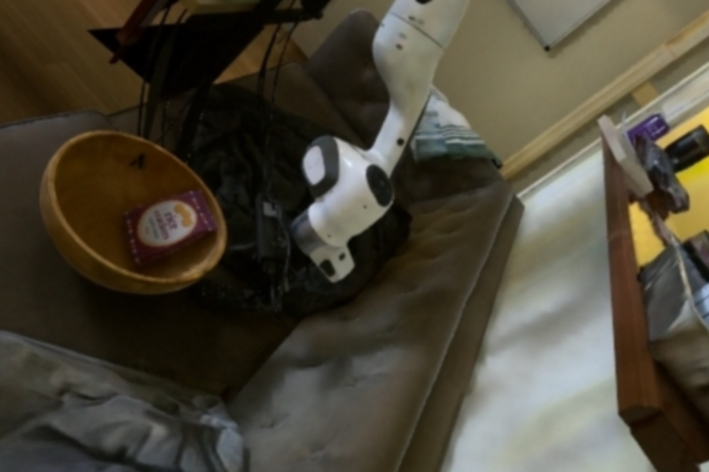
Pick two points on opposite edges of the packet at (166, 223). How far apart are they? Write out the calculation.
Real size ≈ 9.1 cm
Opposite edges: (157, 200), (176, 249)
Apparent size = √((176 − 157)² + (249 − 200)²) = 53 px
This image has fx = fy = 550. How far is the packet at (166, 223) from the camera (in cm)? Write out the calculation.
Distance from the camera = focal length × real size ÷ apparent size = 550 × 9.1 ÷ 53 = 94.4 cm
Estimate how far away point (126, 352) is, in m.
0.846
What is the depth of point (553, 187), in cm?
184.8
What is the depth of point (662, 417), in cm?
52.8
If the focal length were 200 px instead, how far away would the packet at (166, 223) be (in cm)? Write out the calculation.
Distance from the camera = focal length × real size ÷ apparent size = 200 × 9.1 ÷ 53 = 34.3 cm
